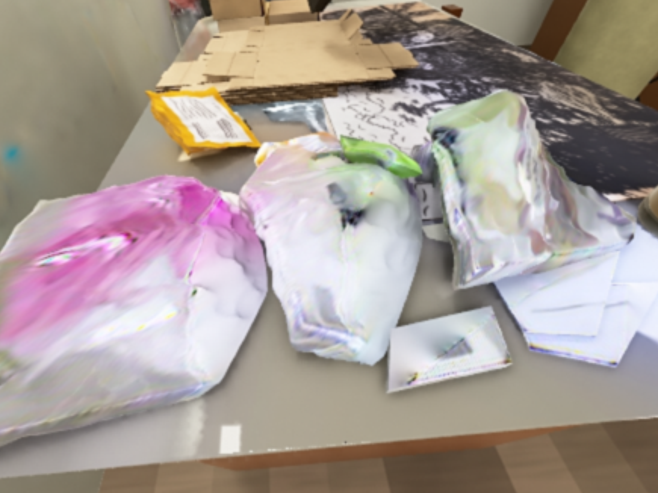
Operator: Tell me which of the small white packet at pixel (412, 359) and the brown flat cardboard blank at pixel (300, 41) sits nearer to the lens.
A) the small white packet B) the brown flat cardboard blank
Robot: A) the small white packet
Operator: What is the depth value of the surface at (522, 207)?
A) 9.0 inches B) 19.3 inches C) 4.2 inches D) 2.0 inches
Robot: A) 9.0 inches
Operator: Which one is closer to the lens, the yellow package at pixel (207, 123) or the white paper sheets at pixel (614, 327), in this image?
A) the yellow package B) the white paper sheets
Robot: B) the white paper sheets
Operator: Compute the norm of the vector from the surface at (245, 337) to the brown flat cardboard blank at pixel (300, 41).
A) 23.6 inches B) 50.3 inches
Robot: A) 23.6 inches
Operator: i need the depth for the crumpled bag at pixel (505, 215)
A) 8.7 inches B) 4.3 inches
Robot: A) 8.7 inches
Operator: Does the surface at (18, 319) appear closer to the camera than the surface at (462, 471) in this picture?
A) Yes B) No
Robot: A) Yes
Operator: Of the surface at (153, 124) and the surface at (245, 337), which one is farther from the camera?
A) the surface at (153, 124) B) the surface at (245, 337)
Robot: A) the surface at (153, 124)
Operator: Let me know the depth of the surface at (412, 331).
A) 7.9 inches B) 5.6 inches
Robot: A) 7.9 inches
